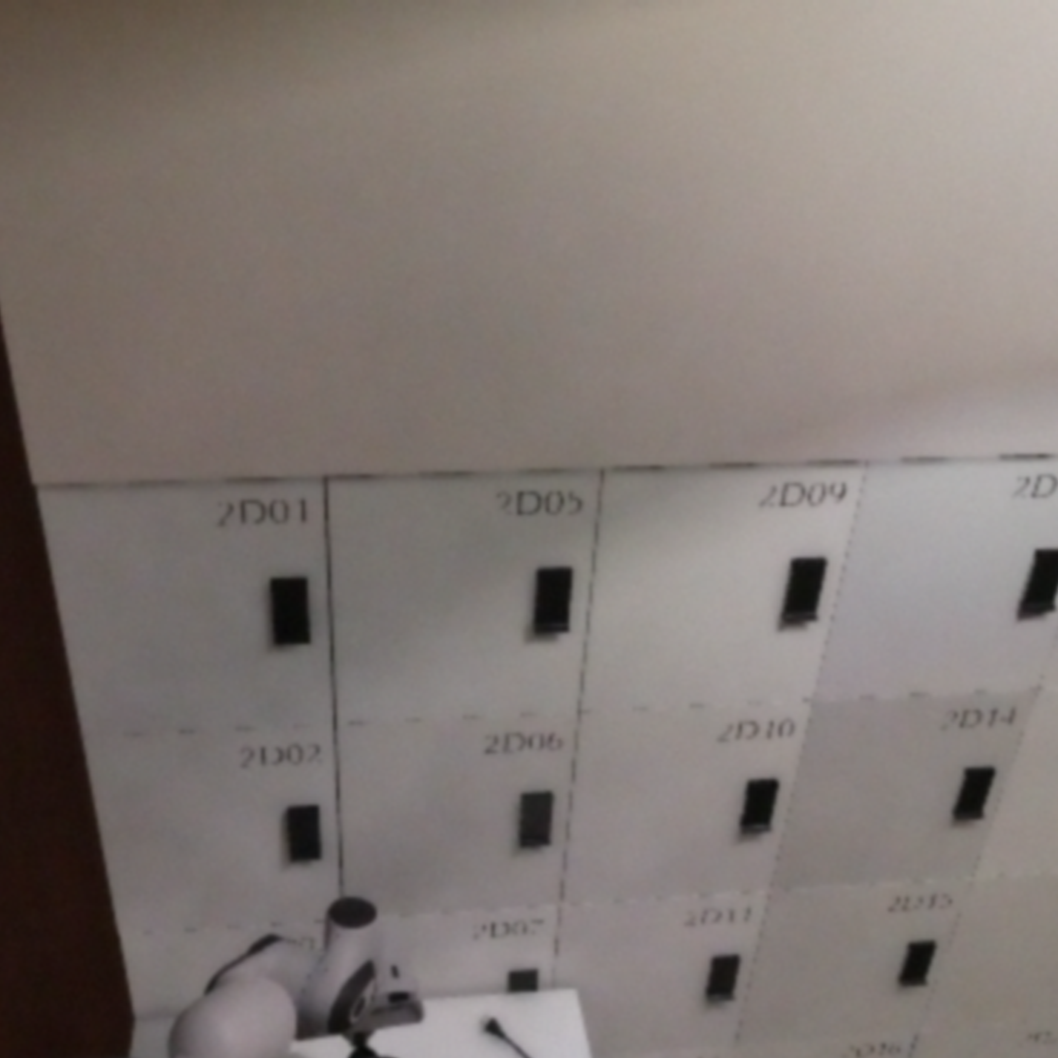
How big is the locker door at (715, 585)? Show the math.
True span: about 38.2 cm
Edge pixels: (590, 585), (838, 585)
Span in pixels = 838 - 590 = 248 px
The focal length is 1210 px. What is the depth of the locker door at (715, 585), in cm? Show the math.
Depth = focal length * true span / span in pixels = 1210 * 38.2 / 248 = 186.4 cm
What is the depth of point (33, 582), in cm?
218.6
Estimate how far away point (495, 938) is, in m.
2.150
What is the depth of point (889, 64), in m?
1.400
